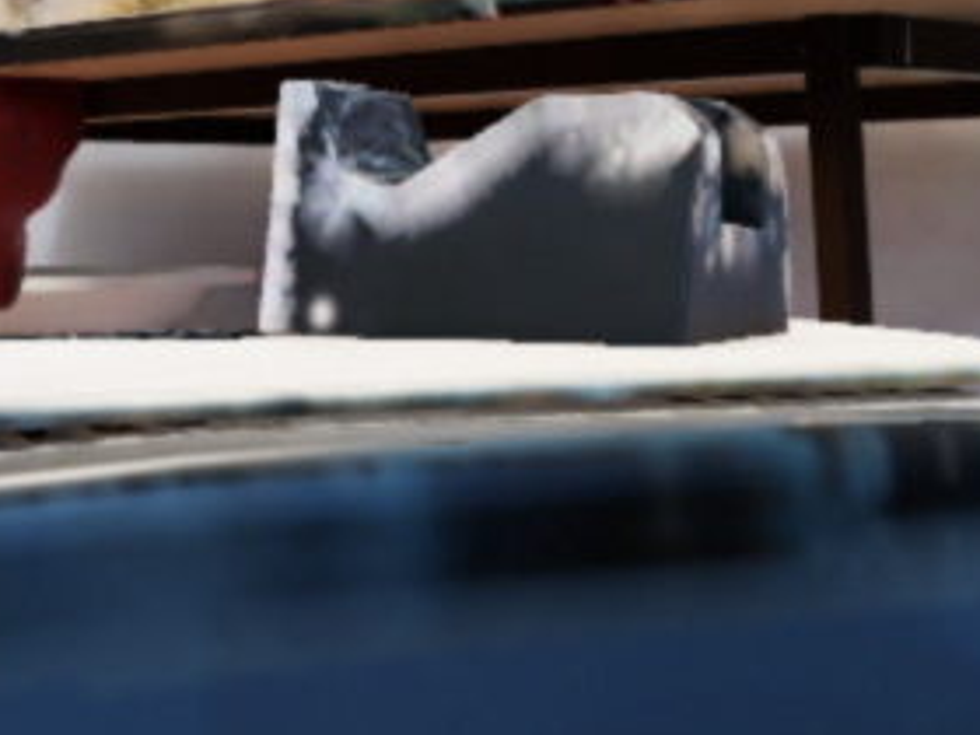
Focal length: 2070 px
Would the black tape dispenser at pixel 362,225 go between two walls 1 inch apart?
No
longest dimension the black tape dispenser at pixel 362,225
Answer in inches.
6.5
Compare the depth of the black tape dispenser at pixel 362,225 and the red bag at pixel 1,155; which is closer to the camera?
black tape dispenser
